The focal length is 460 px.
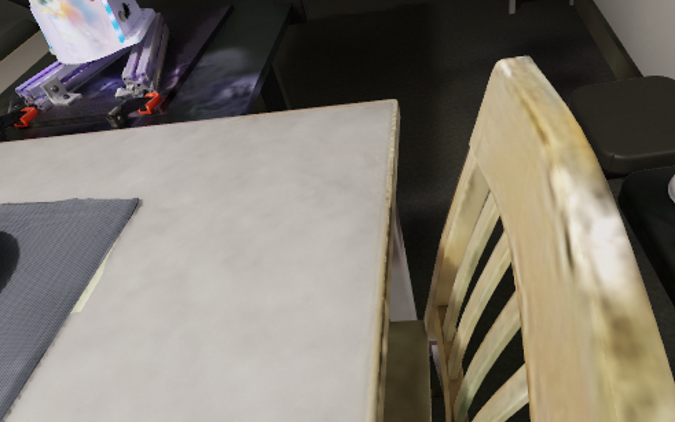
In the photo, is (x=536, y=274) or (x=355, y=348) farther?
(x=355, y=348)

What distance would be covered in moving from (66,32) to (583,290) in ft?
3.093

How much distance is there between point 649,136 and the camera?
994 millimetres

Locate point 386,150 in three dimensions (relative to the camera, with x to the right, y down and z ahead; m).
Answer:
(0.070, -0.074, 0.604)

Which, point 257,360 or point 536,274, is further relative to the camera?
point 257,360

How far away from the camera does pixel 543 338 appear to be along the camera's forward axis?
0.283 metres

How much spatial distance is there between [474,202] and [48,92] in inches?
32.73

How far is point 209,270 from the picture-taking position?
51.6 centimetres

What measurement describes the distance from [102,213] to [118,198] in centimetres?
2.9

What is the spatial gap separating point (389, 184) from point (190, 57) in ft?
2.073

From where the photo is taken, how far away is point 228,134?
721mm

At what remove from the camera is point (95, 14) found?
887 mm

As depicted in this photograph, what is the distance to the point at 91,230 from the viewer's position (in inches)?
24.17

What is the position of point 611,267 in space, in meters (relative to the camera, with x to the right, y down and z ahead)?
(0.157, 0.033, 0.245)

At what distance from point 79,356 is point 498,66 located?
1.619 ft

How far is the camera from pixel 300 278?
1.564 ft

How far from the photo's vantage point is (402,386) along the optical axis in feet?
2.200

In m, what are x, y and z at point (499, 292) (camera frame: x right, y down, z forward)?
(0.478, 0.241, 1.275)

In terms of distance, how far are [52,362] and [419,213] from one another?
4.134 feet

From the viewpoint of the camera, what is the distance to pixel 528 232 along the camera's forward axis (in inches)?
13.51
